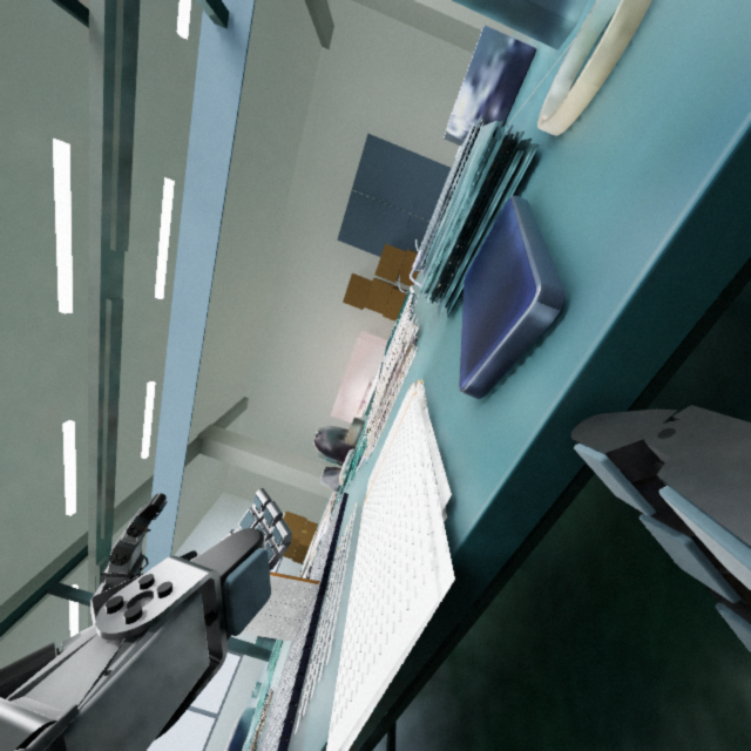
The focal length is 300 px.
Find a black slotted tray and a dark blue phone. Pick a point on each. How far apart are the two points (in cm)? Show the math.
Black slotted tray: at (326, 559), depth ≈ 59.4 cm
Dark blue phone: at (523, 292), depth ≈ 15.1 cm
Difference across the image ≈ 43.7 cm
Depth difference = 59.4 - 15.1 = 44.3 cm
Distance = sqrt(difference across the image^2 + depth difference^2) = sqrt(43.7^2 + 44.3^2) = 62.2 cm
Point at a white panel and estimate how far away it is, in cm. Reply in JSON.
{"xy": [407, 563], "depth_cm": 17.2}
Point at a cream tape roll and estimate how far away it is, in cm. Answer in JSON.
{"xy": [555, 121], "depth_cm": 21.4}
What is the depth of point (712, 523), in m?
0.055
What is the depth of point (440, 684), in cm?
134.4
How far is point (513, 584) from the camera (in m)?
1.138
